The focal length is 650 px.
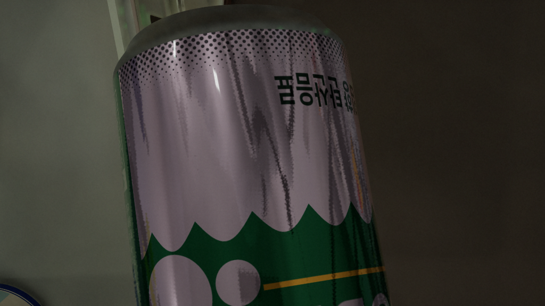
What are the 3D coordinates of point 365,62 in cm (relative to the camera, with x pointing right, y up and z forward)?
(7.0, 6.9, 49.6)

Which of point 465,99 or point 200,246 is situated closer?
point 200,246

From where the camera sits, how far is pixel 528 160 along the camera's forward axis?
0.507 meters

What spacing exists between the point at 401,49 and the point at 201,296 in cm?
40.2

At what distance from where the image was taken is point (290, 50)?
0.413 ft

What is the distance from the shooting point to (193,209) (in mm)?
118

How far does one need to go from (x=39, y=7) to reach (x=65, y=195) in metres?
0.095

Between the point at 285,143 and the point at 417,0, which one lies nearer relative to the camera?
the point at 285,143

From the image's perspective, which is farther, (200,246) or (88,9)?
(88,9)

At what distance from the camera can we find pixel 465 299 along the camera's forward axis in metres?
0.565

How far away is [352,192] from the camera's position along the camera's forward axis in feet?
0.414

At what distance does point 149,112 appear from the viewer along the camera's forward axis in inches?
4.91

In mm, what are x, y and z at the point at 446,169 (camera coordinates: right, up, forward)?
(138, -13, 520)

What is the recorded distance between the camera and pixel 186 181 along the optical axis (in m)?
0.119

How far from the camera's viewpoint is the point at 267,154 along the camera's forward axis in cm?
11.9

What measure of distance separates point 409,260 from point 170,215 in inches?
18.30

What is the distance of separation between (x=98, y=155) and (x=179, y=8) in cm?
10.5
